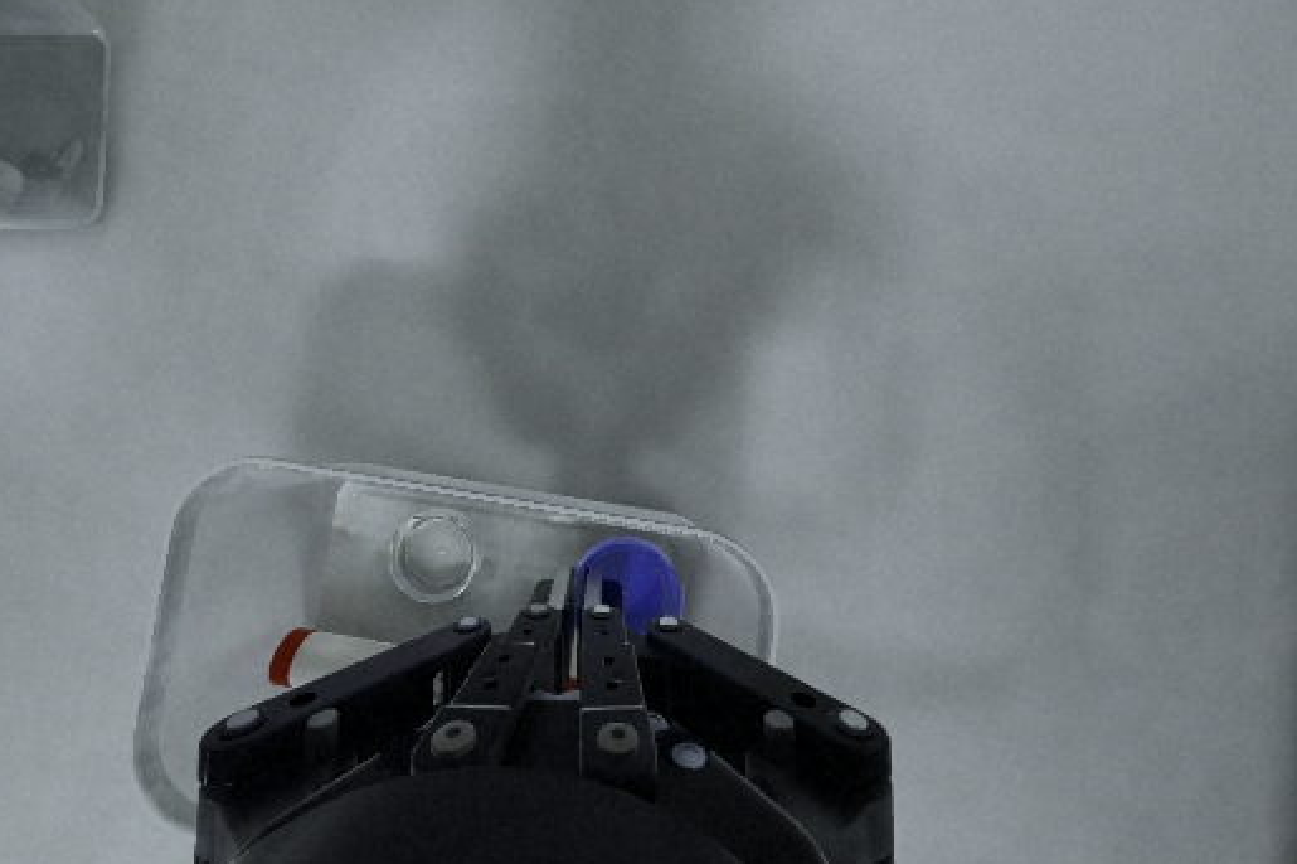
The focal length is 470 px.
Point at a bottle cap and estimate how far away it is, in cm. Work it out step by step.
Pixel: (439, 560)
Opposite edges: (401, 589), (470, 520)
Apparent size = sqrt((470 - 401)^2 + (589 - 520)^2) = 98 px
Actual size: about 3.5 cm
Depth = focal length * actual size / apparent size = 470 * 3.5 / 98 = 16.8 cm
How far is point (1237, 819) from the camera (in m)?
0.177
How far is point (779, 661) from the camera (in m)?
0.181
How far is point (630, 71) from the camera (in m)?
0.190
